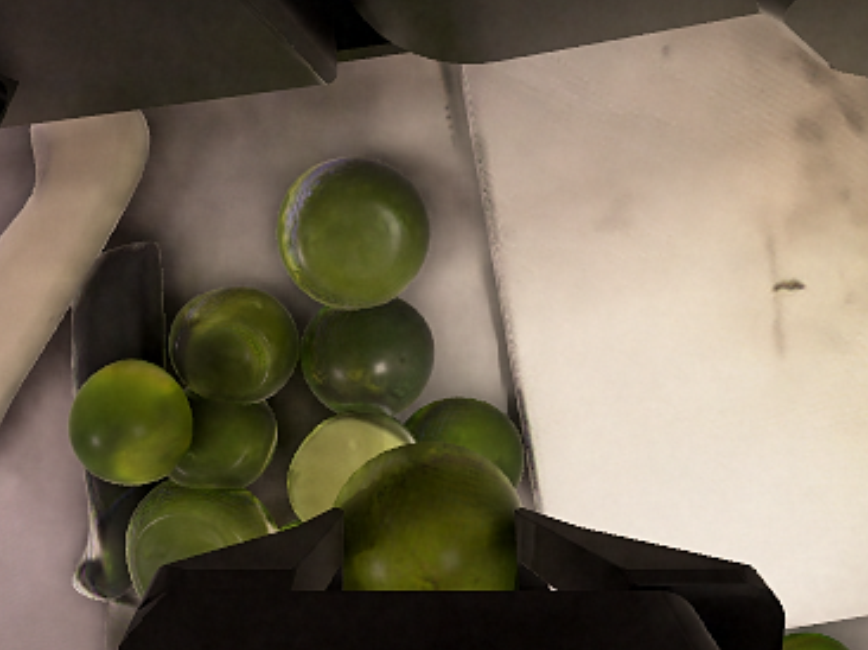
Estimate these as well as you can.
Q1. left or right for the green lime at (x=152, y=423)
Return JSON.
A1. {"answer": "left"}

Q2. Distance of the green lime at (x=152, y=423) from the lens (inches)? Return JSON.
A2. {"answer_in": 10}

